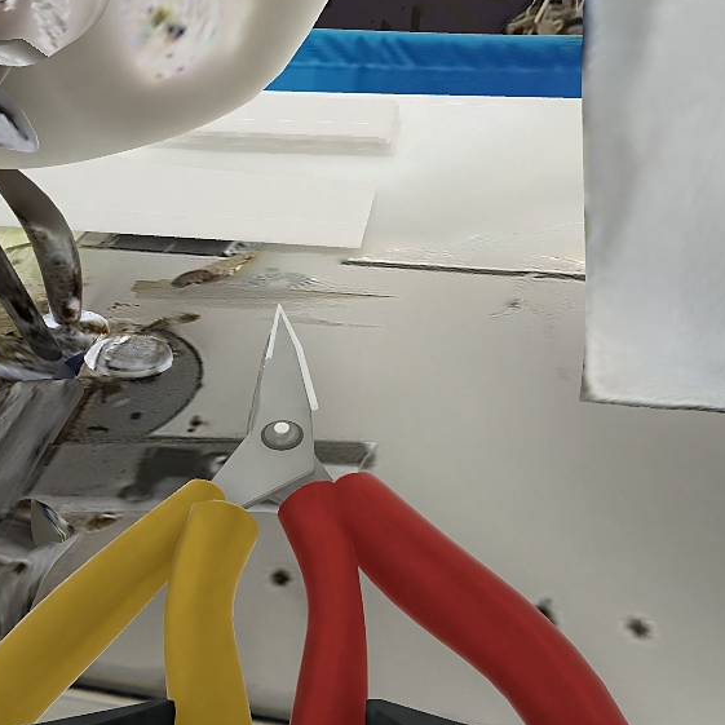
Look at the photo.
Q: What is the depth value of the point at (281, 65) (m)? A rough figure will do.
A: around 0.14 m
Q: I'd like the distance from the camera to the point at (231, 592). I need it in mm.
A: around 106 mm
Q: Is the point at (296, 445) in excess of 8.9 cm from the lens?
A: yep
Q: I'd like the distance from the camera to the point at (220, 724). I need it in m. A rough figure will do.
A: around 0.09 m
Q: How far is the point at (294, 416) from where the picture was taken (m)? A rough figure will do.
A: around 0.14 m
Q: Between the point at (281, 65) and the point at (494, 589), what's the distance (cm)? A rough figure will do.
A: around 11 cm
